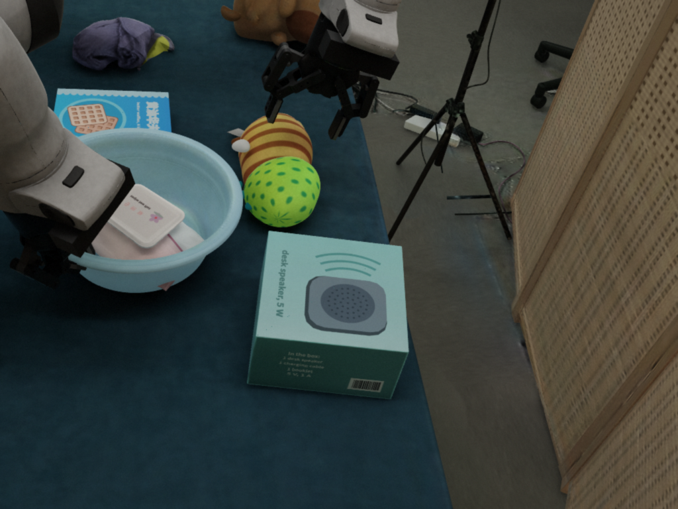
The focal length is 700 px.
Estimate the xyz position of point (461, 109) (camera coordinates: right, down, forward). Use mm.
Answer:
(325, -383, 1864)

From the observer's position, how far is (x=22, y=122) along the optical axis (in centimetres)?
54.3

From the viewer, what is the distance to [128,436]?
0.726m

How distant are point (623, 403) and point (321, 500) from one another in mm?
909

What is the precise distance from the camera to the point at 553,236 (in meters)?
1.750

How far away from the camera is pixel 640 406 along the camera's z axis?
4.310 ft

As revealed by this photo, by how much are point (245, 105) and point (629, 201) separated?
0.806m

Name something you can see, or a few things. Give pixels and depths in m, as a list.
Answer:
- plush toy (284,143): 0.979 m
- purple cloth (118,32): 1.188 m
- green speaker box (325,314): 0.762 m
- light stand (452,106): 1.868 m

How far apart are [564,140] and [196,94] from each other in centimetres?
108.5

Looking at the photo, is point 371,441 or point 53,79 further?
point 53,79

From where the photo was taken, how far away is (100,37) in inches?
45.86

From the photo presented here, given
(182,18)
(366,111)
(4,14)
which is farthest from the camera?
(182,18)

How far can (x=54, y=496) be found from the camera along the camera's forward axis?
0.671 meters

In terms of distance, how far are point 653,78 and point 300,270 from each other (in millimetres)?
951

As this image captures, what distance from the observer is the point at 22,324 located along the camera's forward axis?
0.800 meters

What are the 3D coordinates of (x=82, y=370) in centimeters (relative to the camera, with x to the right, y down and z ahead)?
(-28.1, 12.7, 77.1)

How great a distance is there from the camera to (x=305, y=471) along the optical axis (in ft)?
2.394

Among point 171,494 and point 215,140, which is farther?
point 215,140
